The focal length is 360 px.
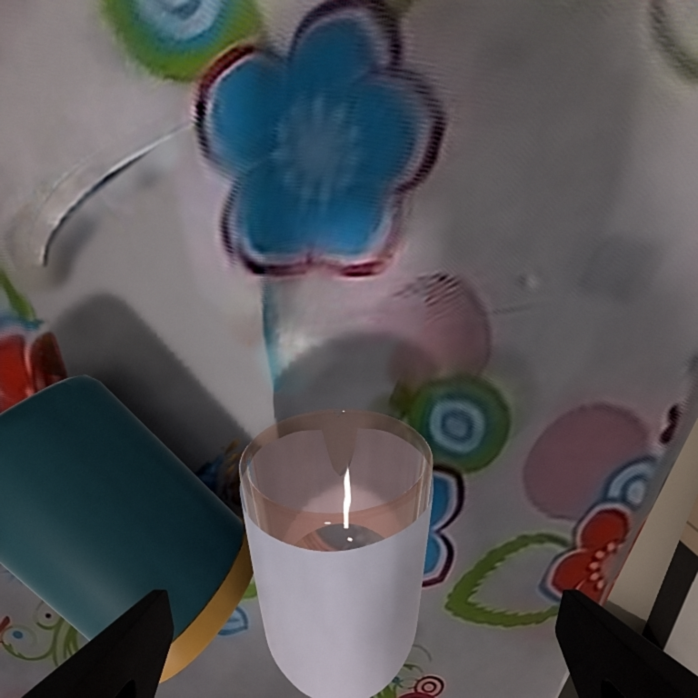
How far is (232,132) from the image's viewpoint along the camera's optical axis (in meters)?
0.134

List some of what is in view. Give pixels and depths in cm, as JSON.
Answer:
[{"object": "white cup", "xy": [313, 539], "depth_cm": 10.2}]

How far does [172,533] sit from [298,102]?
0.164 m

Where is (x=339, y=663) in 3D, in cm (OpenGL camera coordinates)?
(-0.3, -10.4, -11.7)

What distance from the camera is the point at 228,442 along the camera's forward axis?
0.558 feet

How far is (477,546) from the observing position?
0.189 m

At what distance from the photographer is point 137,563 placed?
121 millimetres

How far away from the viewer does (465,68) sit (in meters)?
0.129

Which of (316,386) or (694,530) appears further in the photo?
(694,530)

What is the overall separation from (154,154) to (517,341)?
0.543 feet

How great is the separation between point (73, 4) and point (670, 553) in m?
1.671

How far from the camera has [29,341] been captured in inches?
6.12

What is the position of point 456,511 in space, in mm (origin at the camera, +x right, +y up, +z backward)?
(55, -83, -182)

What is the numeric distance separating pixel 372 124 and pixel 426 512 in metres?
0.139

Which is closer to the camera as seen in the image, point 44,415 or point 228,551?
point 44,415

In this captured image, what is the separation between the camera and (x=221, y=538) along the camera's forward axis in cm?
14.3

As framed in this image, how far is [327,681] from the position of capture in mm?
121

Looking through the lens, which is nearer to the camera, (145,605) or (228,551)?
(145,605)
